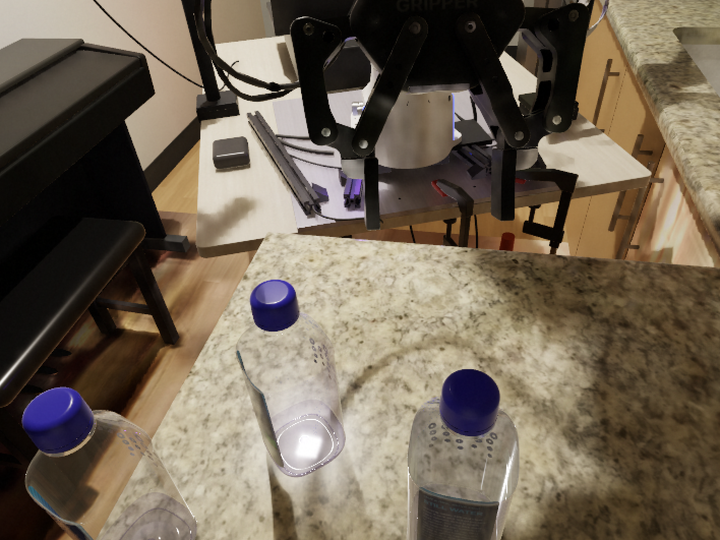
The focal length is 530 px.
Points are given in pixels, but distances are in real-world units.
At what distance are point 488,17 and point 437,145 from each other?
0.582 meters

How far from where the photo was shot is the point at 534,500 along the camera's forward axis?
0.413m

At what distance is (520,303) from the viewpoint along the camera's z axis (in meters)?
0.574

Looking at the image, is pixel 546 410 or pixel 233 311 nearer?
pixel 546 410

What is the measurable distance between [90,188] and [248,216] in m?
1.392

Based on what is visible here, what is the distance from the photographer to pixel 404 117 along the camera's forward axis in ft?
2.572

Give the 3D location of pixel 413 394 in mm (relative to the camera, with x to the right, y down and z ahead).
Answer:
(49, 115, 493)

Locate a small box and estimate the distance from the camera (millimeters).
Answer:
(238, 152), 914 millimeters

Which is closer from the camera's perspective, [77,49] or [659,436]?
[659,436]

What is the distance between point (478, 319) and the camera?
55.9 cm

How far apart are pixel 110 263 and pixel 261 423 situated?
1.076 meters

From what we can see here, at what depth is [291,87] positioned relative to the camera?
17.60 inches

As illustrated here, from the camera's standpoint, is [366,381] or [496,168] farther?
[366,381]

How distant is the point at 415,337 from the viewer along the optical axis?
1.790ft

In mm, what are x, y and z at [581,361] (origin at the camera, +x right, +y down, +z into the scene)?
(212, 87, 511)

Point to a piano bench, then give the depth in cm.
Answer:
[38, 279], 126.4 cm

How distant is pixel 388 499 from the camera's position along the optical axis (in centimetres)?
41.9

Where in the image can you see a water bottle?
[310,428]

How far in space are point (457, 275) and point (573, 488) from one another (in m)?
0.261

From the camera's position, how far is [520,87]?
1.119 meters
